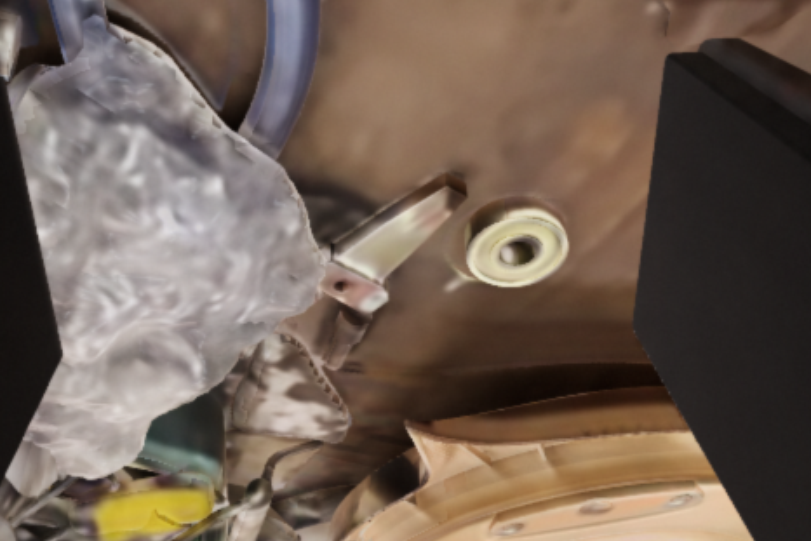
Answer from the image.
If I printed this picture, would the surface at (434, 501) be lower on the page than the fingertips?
Yes.
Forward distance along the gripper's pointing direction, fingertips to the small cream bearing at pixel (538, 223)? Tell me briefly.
Close to 19.2 centimeters.
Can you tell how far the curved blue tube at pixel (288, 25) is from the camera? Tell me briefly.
23.2 centimeters, roughly.
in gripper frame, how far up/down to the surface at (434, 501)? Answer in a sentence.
Go 19.6 centimeters down.
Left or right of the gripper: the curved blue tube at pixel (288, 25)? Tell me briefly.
Left, no doubt.
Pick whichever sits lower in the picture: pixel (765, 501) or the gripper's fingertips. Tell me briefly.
In the picture, pixel (765, 501) appears lower than the gripper's fingertips.
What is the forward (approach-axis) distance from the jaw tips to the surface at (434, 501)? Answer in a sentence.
The surface at (434, 501) is 20.0 centimeters ahead.
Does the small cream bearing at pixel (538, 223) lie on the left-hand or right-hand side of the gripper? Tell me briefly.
Confirmed: right.
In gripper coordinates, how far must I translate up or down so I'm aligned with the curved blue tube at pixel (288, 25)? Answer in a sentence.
Shift 1.3 centimeters down.
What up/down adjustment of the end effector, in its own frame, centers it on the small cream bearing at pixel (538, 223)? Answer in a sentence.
Move the gripper 8.1 centimeters down.
